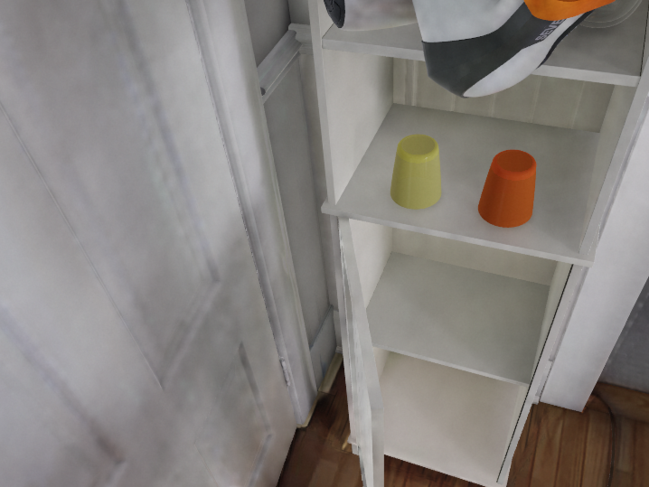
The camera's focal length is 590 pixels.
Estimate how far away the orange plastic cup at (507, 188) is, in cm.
78.7
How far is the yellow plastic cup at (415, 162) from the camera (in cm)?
81.8
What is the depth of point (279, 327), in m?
1.261
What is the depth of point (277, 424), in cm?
139.7
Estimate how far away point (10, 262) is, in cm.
53.0
